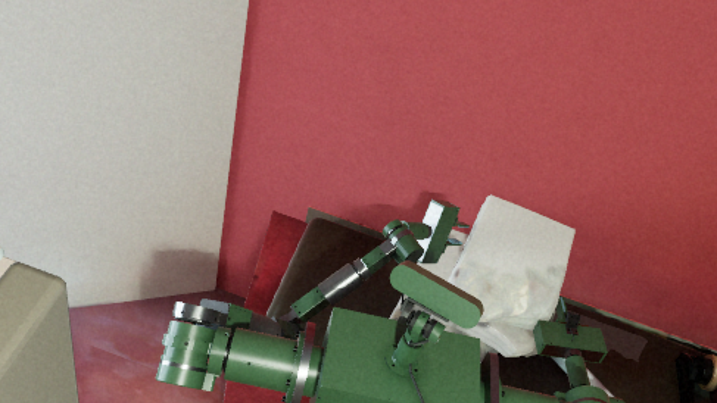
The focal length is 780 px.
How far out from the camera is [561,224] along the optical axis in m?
2.07

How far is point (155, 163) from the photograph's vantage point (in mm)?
2208

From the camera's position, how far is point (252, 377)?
53.68 inches

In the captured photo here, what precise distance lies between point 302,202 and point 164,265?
0.56 metres

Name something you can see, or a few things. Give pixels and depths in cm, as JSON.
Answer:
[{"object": "towel pack", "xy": [502, 240], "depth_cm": 197.8}]

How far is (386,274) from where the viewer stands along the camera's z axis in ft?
7.28

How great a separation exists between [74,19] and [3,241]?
0.81 metres

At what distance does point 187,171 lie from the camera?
226.9 centimetres

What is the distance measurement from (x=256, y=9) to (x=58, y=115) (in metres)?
0.58

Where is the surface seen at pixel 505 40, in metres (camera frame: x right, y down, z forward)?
(0.337, -0.370, 1.799)

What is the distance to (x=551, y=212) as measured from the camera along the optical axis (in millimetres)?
2113

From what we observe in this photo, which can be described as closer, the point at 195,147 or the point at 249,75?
the point at 249,75

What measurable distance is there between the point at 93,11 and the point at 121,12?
0.06 metres

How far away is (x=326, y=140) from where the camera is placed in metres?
2.16

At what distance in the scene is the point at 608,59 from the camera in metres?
1.76

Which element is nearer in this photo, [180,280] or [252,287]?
[252,287]

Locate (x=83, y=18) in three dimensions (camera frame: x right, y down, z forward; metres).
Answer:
(-0.640, -0.426, 1.790)

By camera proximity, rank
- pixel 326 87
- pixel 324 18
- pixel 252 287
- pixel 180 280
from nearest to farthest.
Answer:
1. pixel 324 18
2. pixel 326 87
3. pixel 252 287
4. pixel 180 280
